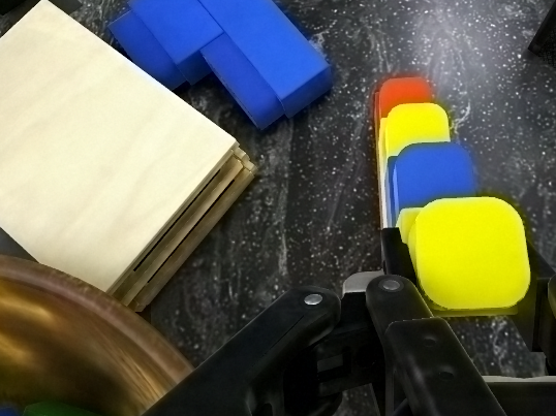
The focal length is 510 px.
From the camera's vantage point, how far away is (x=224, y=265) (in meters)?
0.326

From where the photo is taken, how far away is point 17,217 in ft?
0.950

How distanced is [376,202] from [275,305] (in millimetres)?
212

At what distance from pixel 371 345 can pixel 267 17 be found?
0.850 feet

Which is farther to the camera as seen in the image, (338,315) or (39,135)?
(39,135)

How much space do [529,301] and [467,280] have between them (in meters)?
0.021

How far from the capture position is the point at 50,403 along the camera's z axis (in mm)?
312

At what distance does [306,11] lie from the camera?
0.355 metres

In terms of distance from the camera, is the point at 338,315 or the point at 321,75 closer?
the point at 338,315

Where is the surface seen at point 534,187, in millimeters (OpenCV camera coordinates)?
(162, -13, 301)

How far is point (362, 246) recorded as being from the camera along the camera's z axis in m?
0.313

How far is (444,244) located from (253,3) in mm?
253

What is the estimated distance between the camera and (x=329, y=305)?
0.379 feet

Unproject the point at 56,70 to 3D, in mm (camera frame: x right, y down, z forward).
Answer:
(-127, -82, 307)

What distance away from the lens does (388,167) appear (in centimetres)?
20.5

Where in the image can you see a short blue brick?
(153,28)

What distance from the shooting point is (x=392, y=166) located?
0.204 meters

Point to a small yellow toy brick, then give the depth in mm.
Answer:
(476, 279), 124 mm
